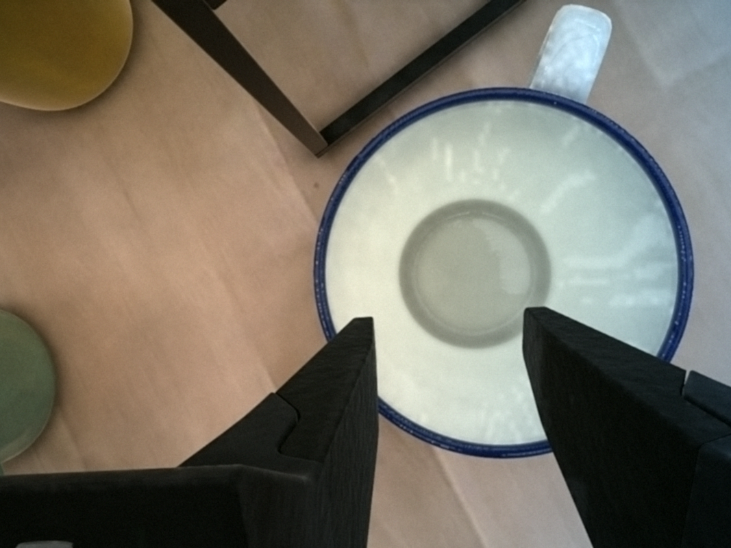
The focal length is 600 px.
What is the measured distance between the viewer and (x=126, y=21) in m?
0.25

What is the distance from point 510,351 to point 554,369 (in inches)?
4.93

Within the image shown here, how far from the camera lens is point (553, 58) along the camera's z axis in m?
0.14

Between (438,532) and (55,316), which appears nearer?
(438,532)

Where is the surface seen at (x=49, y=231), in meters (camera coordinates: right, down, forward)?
(-0.141, -0.019, 0.265)

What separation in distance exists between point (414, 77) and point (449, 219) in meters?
0.06

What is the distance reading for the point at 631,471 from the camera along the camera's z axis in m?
0.07

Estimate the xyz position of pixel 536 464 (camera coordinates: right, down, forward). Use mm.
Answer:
(68, 75, 239)

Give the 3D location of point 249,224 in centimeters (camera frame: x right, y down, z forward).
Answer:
(-4.9, -2.1, 25.3)

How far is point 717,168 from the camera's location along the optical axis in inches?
9.08

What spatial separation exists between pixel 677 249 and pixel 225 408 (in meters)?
0.19

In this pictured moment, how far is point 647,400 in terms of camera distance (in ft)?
0.22

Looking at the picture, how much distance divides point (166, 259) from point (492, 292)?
139mm

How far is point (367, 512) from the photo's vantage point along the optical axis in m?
0.09

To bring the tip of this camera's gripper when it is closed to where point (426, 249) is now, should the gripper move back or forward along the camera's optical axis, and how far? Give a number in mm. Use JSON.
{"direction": "forward", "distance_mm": 126}

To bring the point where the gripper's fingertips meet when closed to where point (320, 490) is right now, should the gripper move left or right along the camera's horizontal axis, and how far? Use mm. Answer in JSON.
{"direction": "left", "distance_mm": 20}

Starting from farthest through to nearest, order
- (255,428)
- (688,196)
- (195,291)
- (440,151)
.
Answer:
(195,291) → (688,196) → (440,151) → (255,428)

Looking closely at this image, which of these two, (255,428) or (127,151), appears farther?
(127,151)

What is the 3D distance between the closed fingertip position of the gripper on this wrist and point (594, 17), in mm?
90

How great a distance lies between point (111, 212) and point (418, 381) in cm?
16.7

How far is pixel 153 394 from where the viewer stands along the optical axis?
0.26 meters

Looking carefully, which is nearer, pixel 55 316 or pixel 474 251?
pixel 474 251

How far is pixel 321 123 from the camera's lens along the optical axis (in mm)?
250

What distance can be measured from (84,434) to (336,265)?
17.7 cm

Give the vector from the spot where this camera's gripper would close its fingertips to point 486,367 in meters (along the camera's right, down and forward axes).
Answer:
(0.026, 0.019, 0.092)

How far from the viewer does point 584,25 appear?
5.60 inches

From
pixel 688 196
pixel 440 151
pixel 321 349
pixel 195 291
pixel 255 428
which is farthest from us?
pixel 195 291
